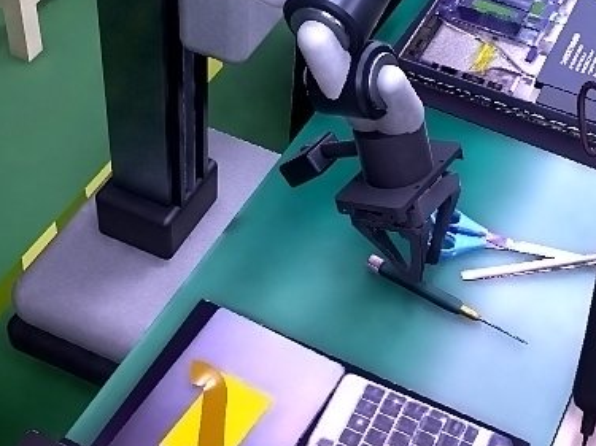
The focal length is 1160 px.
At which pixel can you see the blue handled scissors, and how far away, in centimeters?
[482, 240], 103.8 centimeters

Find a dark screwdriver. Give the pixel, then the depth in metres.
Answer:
(460, 307), 0.980 metres

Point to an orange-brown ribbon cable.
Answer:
[210,434]

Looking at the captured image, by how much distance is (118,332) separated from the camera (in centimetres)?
167.6

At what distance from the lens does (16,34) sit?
2338mm

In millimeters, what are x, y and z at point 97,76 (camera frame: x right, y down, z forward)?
(-402, -294, 2349)

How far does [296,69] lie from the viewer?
1942 millimetres

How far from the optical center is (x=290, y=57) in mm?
2425

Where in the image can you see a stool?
(23, 0)

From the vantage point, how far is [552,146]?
1.137 m

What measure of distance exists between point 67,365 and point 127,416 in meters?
0.895

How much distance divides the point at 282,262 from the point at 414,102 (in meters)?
0.219

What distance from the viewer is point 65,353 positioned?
5.744 feet

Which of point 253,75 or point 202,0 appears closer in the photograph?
point 202,0

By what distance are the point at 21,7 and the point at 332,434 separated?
1624 mm

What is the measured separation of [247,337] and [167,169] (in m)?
0.749

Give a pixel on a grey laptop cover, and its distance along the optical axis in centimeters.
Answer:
(280, 415), 89.8 centimeters

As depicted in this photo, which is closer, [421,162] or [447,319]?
[421,162]

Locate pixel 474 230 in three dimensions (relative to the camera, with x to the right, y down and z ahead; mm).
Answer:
(159, 7, 1046)

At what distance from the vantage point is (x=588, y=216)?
107.8 centimetres

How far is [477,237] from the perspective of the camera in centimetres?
104.2

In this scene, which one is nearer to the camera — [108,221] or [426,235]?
[426,235]
